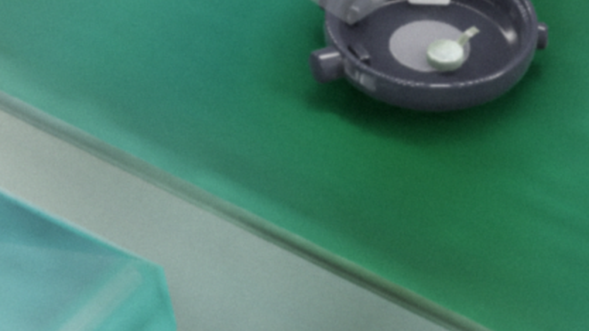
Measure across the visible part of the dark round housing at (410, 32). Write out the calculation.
True span: about 4.8 cm
Edges: (324, 35), (547, 29)
Apparent span = sqrt((547 - 324)^2 + (35 - 29)^2) = 223 px
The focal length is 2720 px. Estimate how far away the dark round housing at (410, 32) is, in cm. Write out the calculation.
Depth = focal length * true span / apparent span = 2720 * 4.8 / 223 = 58.5 cm
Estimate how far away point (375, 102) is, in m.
0.572
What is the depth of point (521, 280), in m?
0.534
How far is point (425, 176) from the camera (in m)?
0.555
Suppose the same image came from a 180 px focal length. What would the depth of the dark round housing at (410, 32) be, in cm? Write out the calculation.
Depth = focal length * true span / apparent span = 180 * 4.8 / 223 = 3.9 cm
